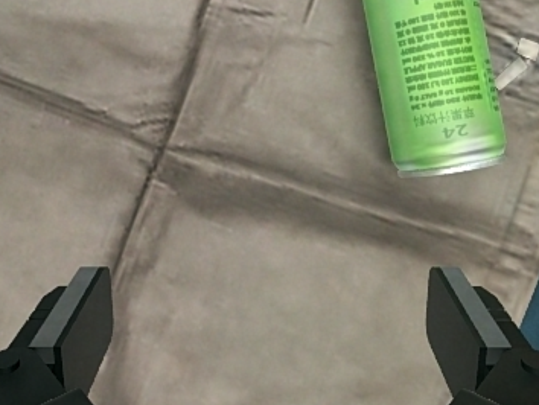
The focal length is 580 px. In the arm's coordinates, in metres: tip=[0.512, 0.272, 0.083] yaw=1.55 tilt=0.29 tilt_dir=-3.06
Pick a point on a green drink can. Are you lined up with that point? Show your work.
Green drink can: pixel (443, 5)
Spot straight below the gripper: (277, 215)
Error right in the picture ≈ 0.079 m
Error up in the picture ≈ 0.105 m
Picture right, in the arm's axes = (cos(yaw), sin(yaw)) = (cos(1.55), sin(1.55)) = (0.021, 1.000)
Picture up, in the arm's axes = (-sin(yaw), cos(yaw)) = (-1.000, 0.021)
Move = error right × picture right + error up × picture up = 0.079 × (0.021, 1.000) + 0.105 × (-1.000, 0.021) = (-0.103, 0.081) m
New position = tip + move = (0.512, 0.272) + (-0.103, 0.081) = (0.409, 0.353) m
Length of the move = √((-0.103)² + 0.081²) = 0.131 m
Lined up (within 0.02 m)? 0.131 ≥ 0.02, so no
